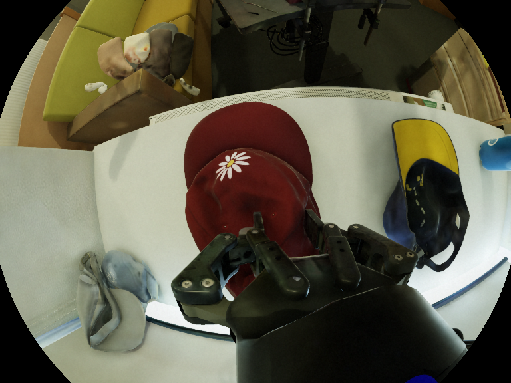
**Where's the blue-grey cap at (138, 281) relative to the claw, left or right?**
Looks like left.

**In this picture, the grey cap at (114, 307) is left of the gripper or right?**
From what I can see, left.

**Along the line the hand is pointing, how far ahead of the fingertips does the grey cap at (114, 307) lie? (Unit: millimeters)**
Approx. 51 mm.

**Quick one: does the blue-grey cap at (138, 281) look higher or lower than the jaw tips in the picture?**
In the picture, the blue-grey cap at (138, 281) appears lower than the jaw tips.

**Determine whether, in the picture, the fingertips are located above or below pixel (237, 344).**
In the picture, the fingertips are above pixel (237, 344).

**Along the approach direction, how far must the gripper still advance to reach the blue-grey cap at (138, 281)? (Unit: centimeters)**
Roughly 12.3 cm ahead of the tips.

